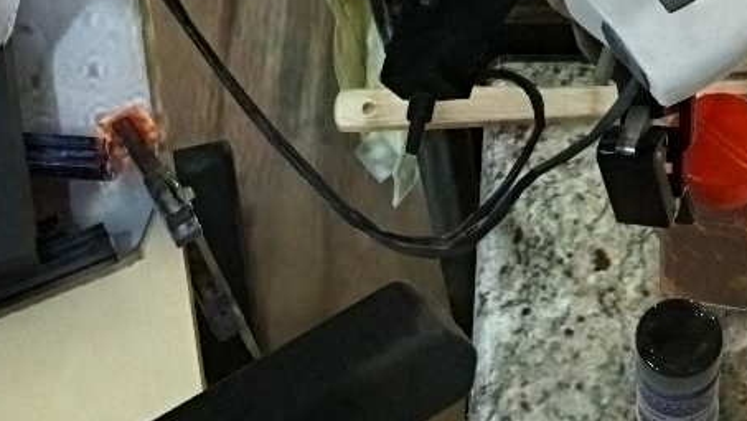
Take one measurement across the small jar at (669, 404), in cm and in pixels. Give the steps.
Real size ≈ 4.4 cm
Endpoints: (636, 403), (718, 407)
Apparent size = √((718 − 636)² + (407 − 403)²) = 82 px
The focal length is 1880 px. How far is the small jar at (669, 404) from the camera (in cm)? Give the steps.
Distance = focal length × real size ÷ apparent size = 1880 × 4.4 ÷ 82 = 100.9 cm
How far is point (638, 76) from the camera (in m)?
0.777
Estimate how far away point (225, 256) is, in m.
1.986
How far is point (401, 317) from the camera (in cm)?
59.3
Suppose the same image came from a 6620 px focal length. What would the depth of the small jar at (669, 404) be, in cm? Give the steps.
Distance = focal length × real size ÷ apparent size = 6620 × 4.4 ÷ 82 = 355.2 cm
